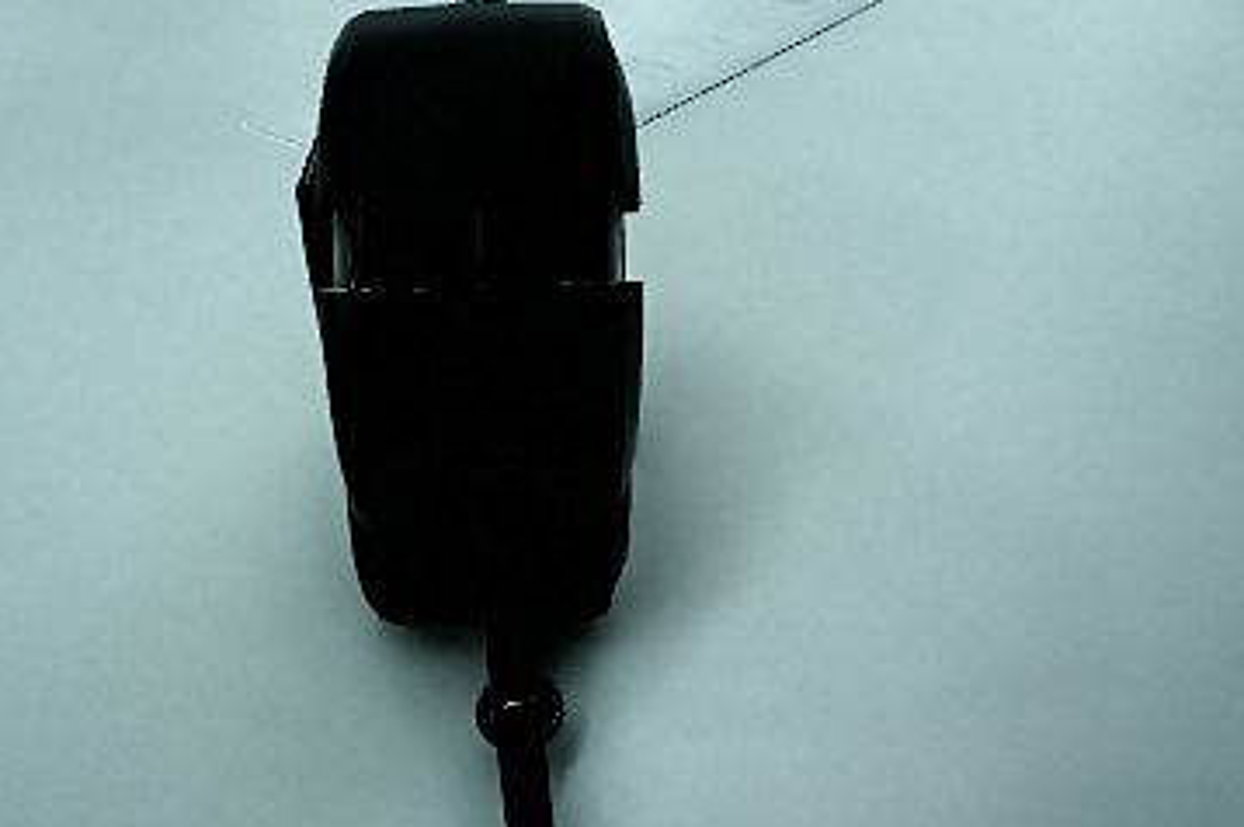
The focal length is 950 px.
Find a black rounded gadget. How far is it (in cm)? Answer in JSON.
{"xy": [536, 154], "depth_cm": 11.3}
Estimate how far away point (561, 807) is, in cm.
12.6
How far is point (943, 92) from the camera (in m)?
0.35
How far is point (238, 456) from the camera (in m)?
0.19
